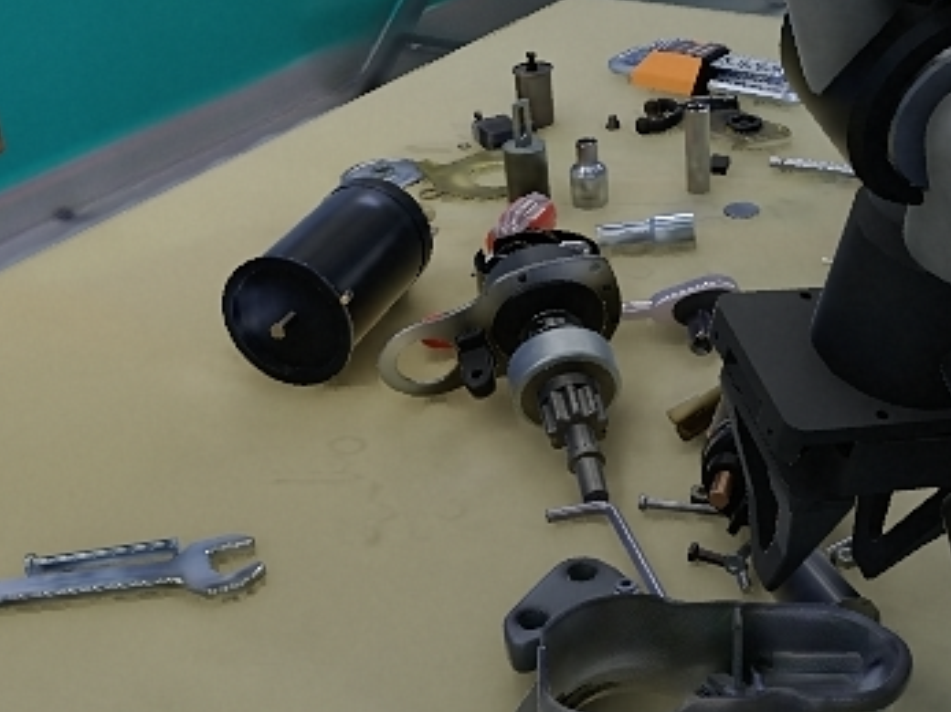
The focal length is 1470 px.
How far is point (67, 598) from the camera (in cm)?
57.3
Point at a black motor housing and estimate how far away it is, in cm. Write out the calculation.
Pixel: (332, 253)
Edge pixels: (287, 231), (376, 320)
Size in the image = √((376 − 287)² + (320 − 231)²) = 126 px
Physical size ≈ 5.9 cm
Depth = focal length × physical size / size in the image = 1470 × 5.9 / 126 = 68.8 cm
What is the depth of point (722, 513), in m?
0.575
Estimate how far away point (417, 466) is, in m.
0.638
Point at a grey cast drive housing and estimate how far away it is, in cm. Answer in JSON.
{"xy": [831, 685], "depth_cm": 47.6}
